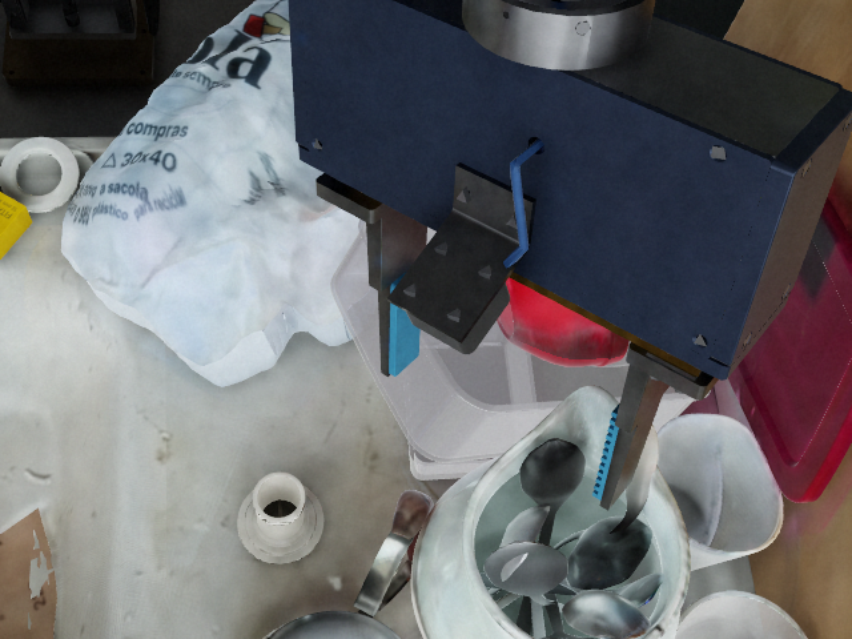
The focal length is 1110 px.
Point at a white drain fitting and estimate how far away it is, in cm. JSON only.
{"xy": [278, 542], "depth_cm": 63.8}
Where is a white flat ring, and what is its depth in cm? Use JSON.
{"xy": [41, 143], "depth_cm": 73.2}
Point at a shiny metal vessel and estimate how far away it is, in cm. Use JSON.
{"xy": [378, 585], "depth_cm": 54.2}
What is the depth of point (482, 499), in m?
0.508
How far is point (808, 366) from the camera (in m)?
0.562
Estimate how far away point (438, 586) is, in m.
0.529
